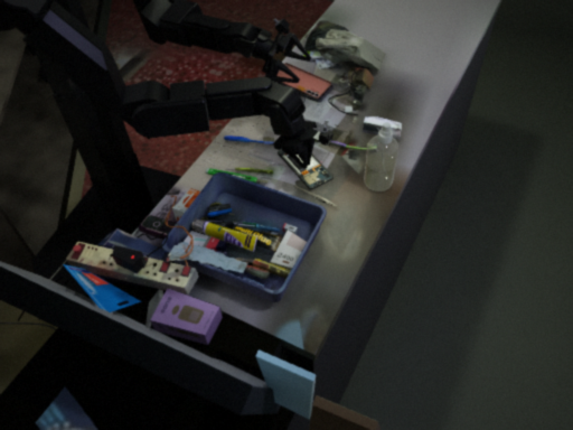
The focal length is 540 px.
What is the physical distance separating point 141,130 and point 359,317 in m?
0.79

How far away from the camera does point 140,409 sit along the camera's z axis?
1017 millimetres

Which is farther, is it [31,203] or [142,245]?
[31,203]

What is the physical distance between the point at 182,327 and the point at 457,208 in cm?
159.6

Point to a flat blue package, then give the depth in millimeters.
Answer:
[106,292], 1090 millimeters

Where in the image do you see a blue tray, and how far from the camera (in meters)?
[274,209], 1.304 meters

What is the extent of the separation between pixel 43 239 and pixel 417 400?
1.60 m

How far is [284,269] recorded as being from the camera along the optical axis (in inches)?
46.36

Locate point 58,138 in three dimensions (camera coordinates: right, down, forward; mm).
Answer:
(-1105, -372, 2629)

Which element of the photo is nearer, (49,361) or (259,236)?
(49,361)

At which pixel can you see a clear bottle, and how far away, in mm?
[376,153], 1239 mm

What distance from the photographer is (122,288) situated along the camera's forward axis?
1187mm

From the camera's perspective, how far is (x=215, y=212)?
128.0 centimetres

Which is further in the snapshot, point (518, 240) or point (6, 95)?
point (518, 240)

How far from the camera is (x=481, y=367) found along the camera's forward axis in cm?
188.5

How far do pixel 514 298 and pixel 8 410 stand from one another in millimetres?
1728

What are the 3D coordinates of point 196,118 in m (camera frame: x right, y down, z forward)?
(-0.200, -0.215, 1.205)

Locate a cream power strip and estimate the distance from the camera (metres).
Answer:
(100, 256), 1.163 metres

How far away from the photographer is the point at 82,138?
1547mm

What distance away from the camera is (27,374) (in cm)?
106.9

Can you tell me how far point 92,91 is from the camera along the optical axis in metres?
1.15
